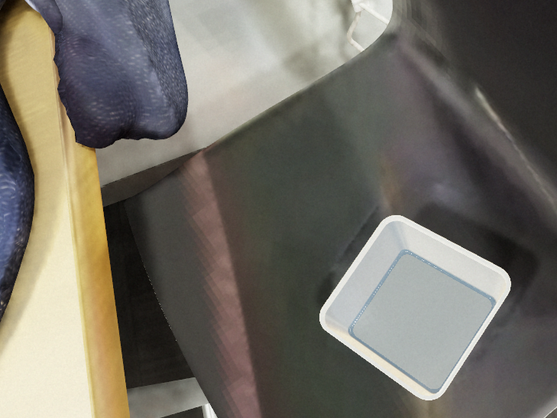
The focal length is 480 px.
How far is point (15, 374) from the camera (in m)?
0.277
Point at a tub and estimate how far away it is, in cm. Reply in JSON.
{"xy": [438, 303], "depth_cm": 50.0}
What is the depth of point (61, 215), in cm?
28.6
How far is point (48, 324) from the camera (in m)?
0.275
